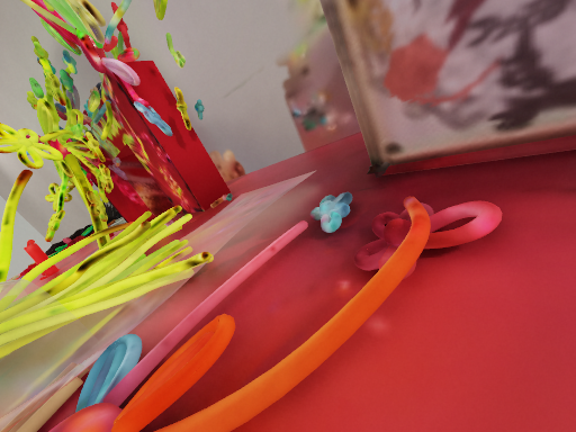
<question>Q: distance between the wooden stick at pixel (41, 415) and the large yellow flower at pixel (68, 161) in cm? Digits only.</question>
<answer>38.3</answer>
<question>For the large yellow flower at pixel (68, 161) and the wooden stick at pixel (41, 415), whose distance to the camera is larger?</question>
<answer>large yellow flower</answer>
<question>Give me the depth of the spot at (187, 192). Give it in cm. Digits only.</question>
<answer>33.6</answer>
<question>What's the range from the camera to the spot at (140, 143) in cm? Digits only.</question>
<answer>33.5</answer>
<question>The spot at (187, 192) to the spot at (171, 118), how far in cm? Digits only.</question>
<answer>10.7</answer>
<question>i need the depth for the spot at (127, 248)
Give it in cm. Digits only.</question>
<answer>17.9</answer>
<question>distance the spot at (363, 35) and the spot at (354, 23)
Give it in cm. Digits only.</question>
<answer>0.9</answer>
<question>closer one? the spot at (426, 141) / the spot at (171, 118)</question>
<answer>spot at (426, 141)</answer>
